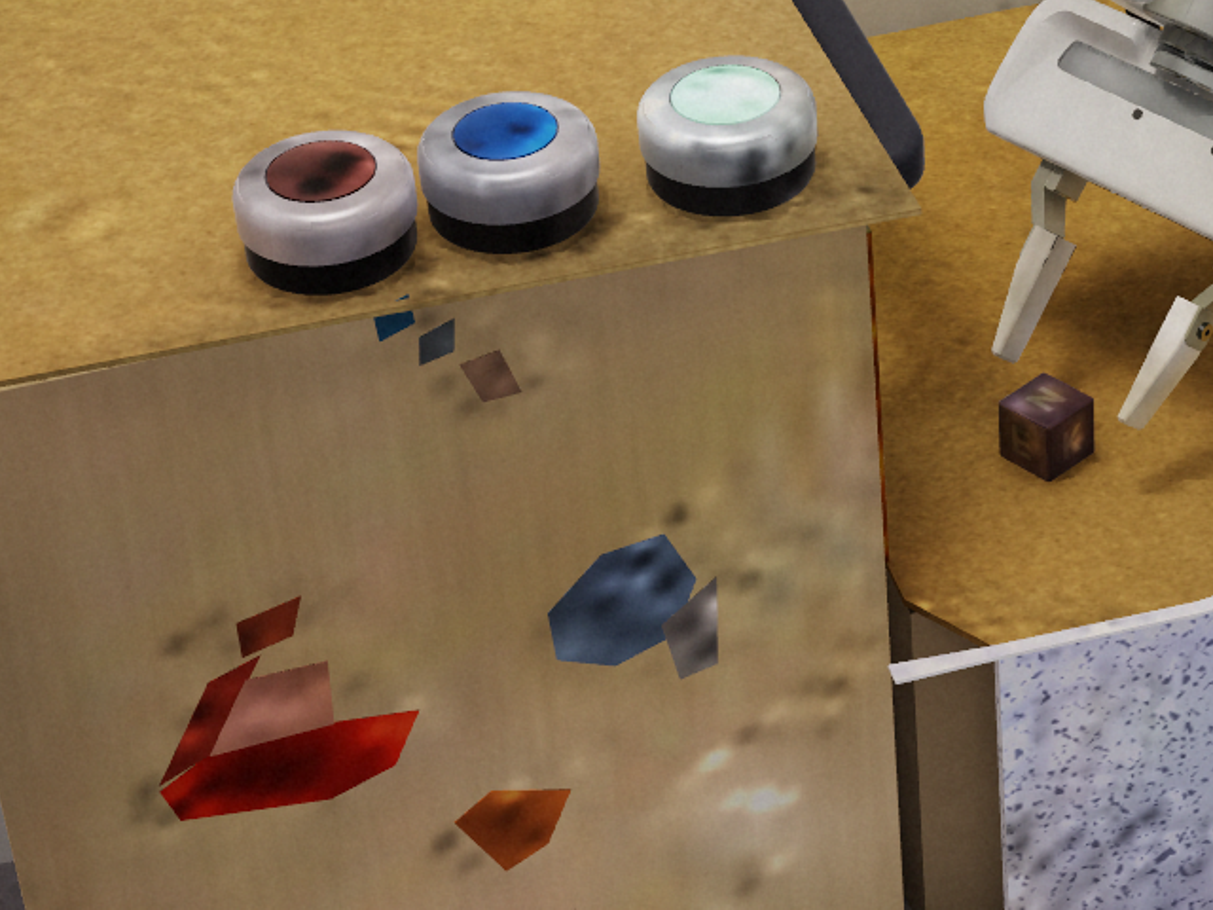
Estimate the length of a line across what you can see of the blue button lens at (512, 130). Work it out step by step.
Actual size ≈ 4.1 cm
Edges: (455, 140), (555, 123)
Size in pixels = √((555 - 455)² + (140 - 123)²) = 101 px
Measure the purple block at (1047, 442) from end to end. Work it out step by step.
Actual size ≈ 5.0 cm
Edges: (1047, 373), (1047, 481)
Size in pixels = 481 - 373 = 108 px
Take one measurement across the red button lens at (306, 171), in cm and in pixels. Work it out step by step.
Actual size ≈ 4.3 cm
Edges: (267, 171), (374, 171)
Size in pixels = 374 - 267 = 107 px
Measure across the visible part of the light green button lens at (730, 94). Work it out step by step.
Actual size ≈ 4.4 cm
Edges: (670, 94), (778, 94)
Size in pixels = 778 - 670 = 108 px
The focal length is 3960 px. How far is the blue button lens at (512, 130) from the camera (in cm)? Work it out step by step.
Depth = focal length × actual size / size in pixels = 3960 × 4.1 / 101 = 160.8 cm
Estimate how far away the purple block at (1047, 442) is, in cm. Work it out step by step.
Depth = focal length × actual size / size in pixels = 3960 × 5.0 / 108 = 183.3 cm
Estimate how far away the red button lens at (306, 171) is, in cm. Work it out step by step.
Depth = focal length × actual size / size in pixels = 3960 × 4.3 / 107 = 159.1 cm
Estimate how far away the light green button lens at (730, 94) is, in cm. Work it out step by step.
Depth = focal length × actual size / size in pixels = 3960 × 4.4 / 108 = 161.3 cm
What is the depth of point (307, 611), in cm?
163.7
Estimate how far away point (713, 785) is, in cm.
175.1
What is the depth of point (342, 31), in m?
1.73
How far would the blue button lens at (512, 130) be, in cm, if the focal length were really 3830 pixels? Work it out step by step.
Depth = focal length × actual size / size in pixels = 3830 × 4.1 / 101 = 155.5 cm
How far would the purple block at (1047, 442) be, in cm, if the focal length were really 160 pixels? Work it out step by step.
Depth = focal length × actual size / size in pixels = 160 × 5.0 / 108 = 7.4 cm
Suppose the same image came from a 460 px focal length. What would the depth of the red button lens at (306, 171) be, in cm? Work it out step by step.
Depth = focal length × actual size / size in pixels = 460 × 4.3 / 107 = 18.5 cm
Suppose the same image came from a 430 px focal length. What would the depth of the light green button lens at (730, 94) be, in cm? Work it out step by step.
Depth = focal length × actual size / size in pixels = 430 × 4.4 / 108 = 17.5 cm
